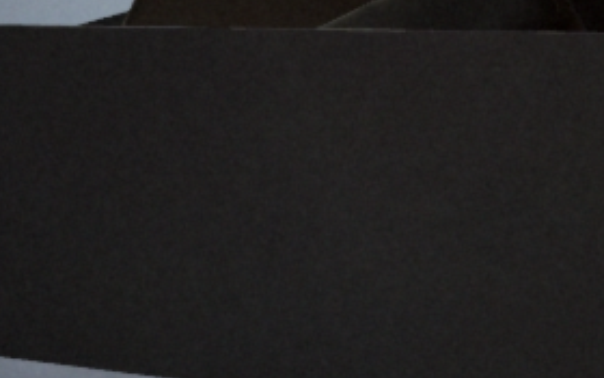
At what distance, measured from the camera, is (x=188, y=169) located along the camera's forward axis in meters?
0.55

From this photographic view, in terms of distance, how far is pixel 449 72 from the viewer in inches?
21.30

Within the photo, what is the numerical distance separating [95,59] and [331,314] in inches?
3.62

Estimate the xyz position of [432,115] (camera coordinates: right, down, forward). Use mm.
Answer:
(24, -13, 536)

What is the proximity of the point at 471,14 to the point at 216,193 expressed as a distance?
33.1cm

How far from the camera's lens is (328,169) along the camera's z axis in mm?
537

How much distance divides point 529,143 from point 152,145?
7.7 centimetres

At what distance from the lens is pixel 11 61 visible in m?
0.59

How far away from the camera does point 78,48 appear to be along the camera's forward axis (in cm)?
58.3

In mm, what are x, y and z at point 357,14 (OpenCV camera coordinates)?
(16, -52, 879)

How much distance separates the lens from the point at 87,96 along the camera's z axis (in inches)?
22.57

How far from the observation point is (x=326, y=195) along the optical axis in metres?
0.53

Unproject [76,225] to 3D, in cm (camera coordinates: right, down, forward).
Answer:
(-4.2, 0.7, 55.1)

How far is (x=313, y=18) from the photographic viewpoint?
2.993ft

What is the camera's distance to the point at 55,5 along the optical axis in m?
2.07
